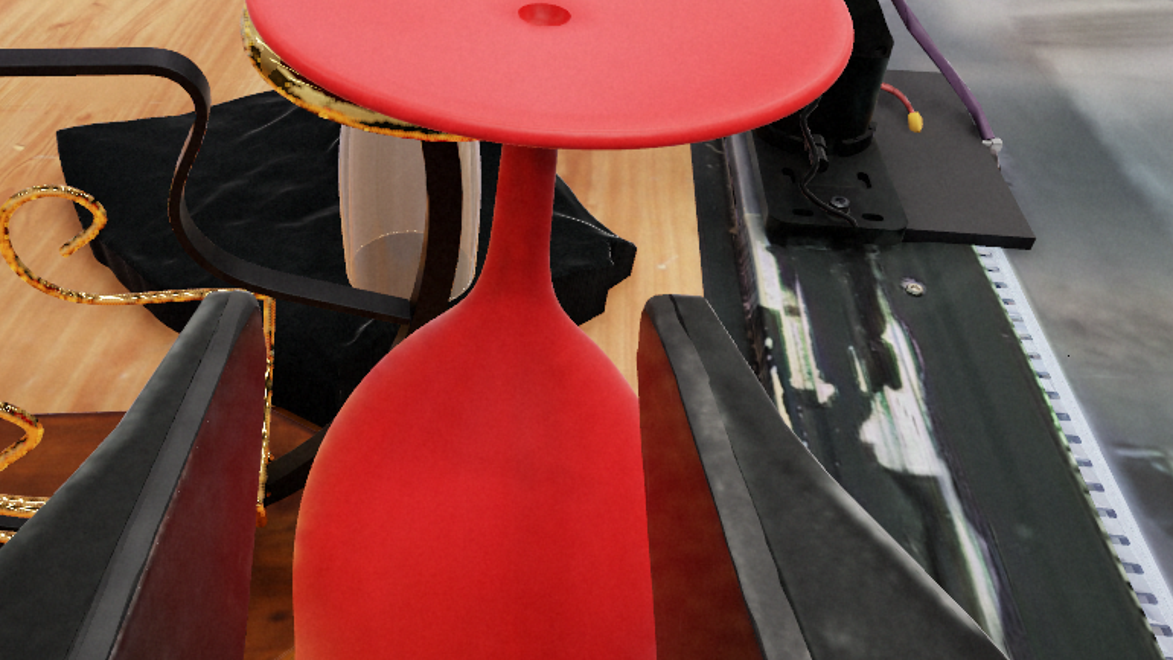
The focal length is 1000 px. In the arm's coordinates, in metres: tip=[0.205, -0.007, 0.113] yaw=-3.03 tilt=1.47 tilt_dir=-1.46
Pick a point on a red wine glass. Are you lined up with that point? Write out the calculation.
Red wine glass: at (535, 540)
Where the gripper would land if lowered straight down: (459, 627)
Offset right in the picture ~ 0.012 m
Offset up in the picture ~ 0.008 m
Picture right, in the arm's axes = (cos(yaw), sin(yaw)) = (cos(-3.03), sin(-3.03)) = (-0.994, -0.111)
Picture up, in the arm's axes = (-sin(yaw), cos(yaw)) = (0.111, -0.994)
Move = offset right * picture right + offset up * picture up = 0.012 * (-0.994, -0.111) + 0.008 * (0.111, -0.994) = (-0.011, -0.009) m
Target = tip + move = (0.205, -0.007) + (-0.011, -0.009) = (0.194, -0.016) m
Distance to move = sqrt((-0.011)**2 + (-0.009)**2) = 0.014 m
Lined up (within 0.02 m)? 0.014 < 0.02, so yes
